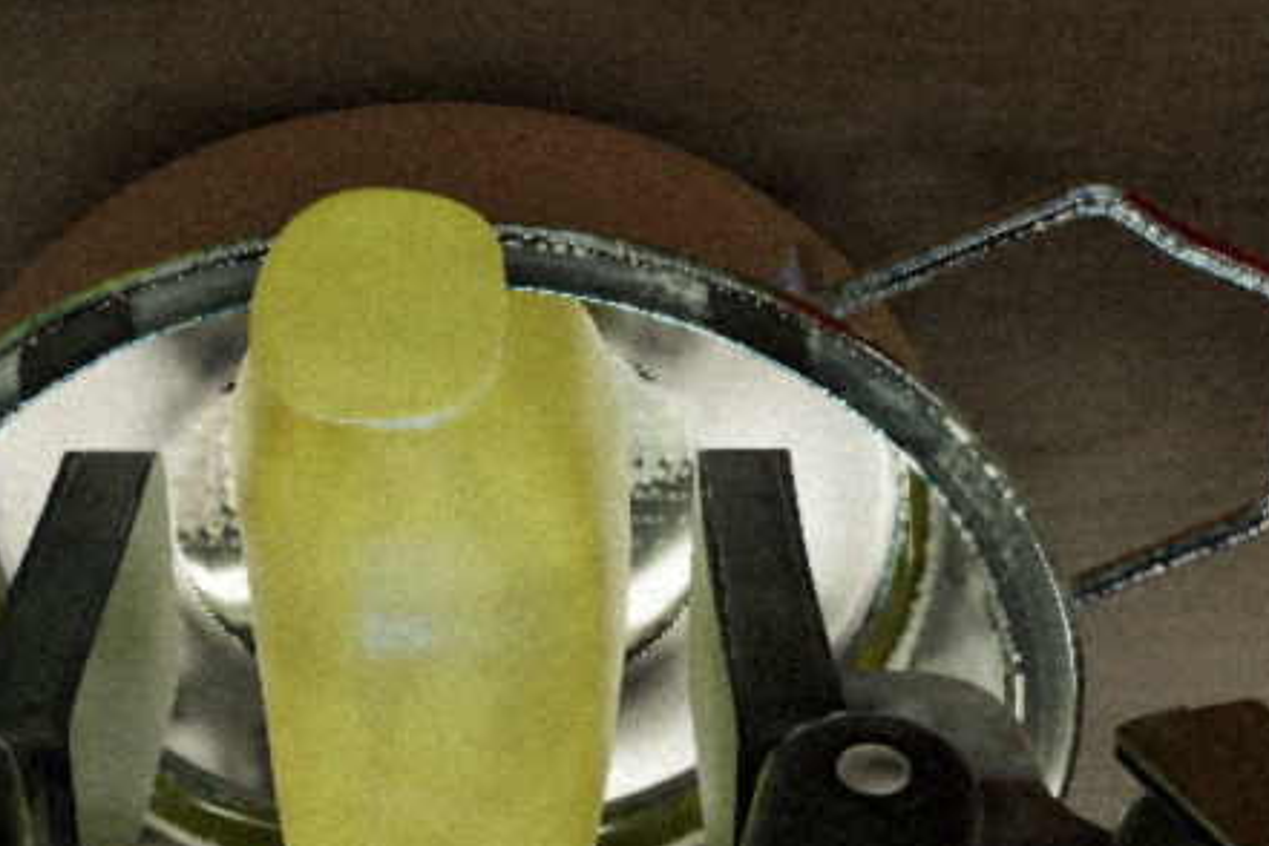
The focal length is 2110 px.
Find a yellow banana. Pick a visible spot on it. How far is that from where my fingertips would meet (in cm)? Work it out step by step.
Where the fingertips would meet: at (426, 544), depth ~ 16.8 cm
Yellow banana: at (387, 444), depth ~ 13.8 cm
Ahead = object depth - fingertip depth = 13.8 - 16.8 = -3.0 cm
Right of the fingertips ~ -0.1 cm
Down from the fingertips ~ -0.9 cm
Distance = sqrt(ahead**2 + right**2 + down**2) = sqrt((-3.0)**2 + (-0.1)**2 + (-0.9)**2) = 3.1 cm
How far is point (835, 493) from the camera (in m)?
0.188
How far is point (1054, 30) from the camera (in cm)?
16.3
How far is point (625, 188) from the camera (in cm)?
15.4
